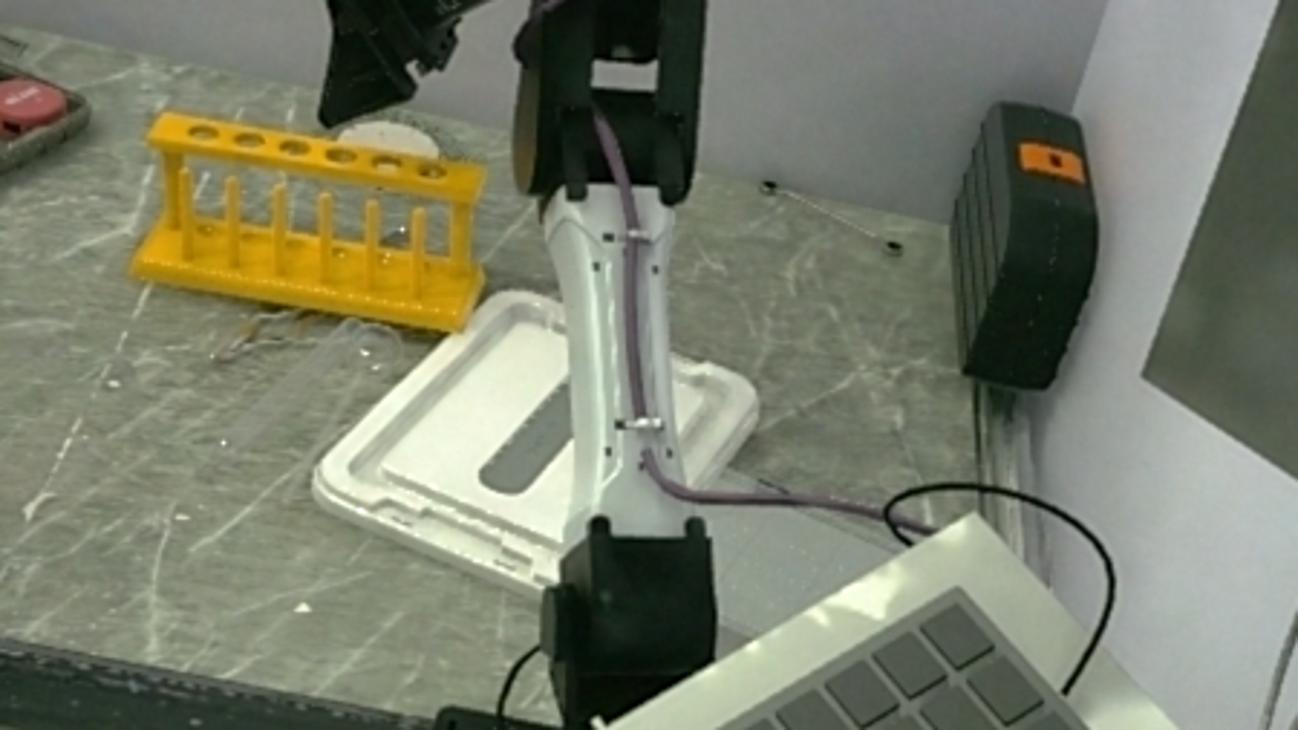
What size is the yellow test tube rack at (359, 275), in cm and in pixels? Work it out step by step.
True size ≈ 21.8 cm
Edge pixels: (164, 198), (469, 249)
Size in pixels = √((469 - 164)² + (249 - 198)²) = 309 px
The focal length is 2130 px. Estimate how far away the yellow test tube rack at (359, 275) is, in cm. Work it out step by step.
Depth = focal length × true size / size in pixels = 2130 × 21.8 / 309 = 150.3 cm
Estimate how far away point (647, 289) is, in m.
1.131
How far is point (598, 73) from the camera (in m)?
1.724
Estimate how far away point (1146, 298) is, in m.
1.411
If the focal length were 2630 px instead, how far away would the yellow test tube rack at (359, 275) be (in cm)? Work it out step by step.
Depth = focal length × true size / size in pixels = 2630 × 21.8 / 309 = 185.5 cm
